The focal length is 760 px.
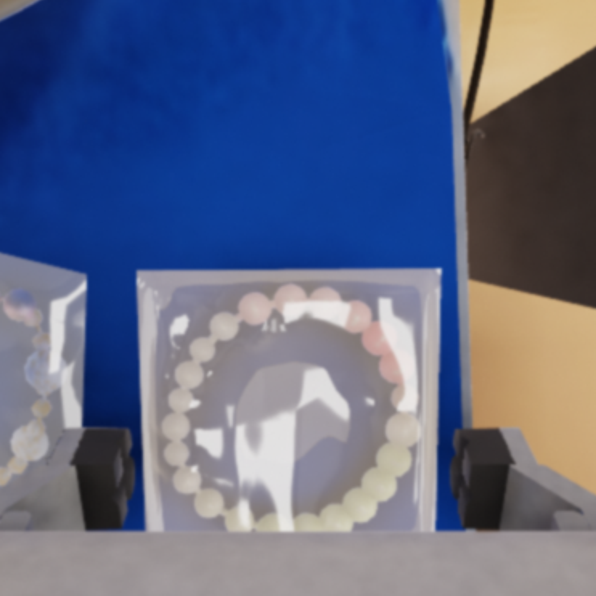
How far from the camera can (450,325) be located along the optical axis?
0.190 m

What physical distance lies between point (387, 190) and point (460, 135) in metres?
0.022

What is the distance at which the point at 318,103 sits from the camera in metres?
0.185

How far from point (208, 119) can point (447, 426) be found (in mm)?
97

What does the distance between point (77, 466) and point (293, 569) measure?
6.3cm

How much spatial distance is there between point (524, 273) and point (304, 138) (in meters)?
0.404

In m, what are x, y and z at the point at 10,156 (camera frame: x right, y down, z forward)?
(-0.070, -0.034, 0.185)

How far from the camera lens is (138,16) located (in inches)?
7.21

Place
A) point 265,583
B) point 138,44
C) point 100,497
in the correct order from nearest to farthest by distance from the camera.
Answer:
point 265,583, point 100,497, point 138,44

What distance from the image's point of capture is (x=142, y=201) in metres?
0.187

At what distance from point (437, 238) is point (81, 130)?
91 millimetres

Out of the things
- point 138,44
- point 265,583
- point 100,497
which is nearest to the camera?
point 265,583

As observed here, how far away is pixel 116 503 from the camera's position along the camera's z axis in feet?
0.537

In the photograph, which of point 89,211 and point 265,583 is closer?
point 265,583

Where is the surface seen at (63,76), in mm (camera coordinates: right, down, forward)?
(-56, -53, 184)

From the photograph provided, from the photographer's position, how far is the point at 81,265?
0.188 metres

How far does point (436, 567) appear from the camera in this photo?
0.119 meters

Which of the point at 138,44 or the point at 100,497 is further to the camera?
the point at 138,44

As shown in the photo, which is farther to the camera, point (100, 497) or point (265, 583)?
point (100, 497)

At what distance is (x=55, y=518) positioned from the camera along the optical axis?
0.514 ft

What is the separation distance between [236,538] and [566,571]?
54 mm

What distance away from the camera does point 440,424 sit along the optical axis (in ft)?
0.630

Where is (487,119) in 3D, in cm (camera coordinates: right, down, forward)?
(15.3, -14.4, 62.6)
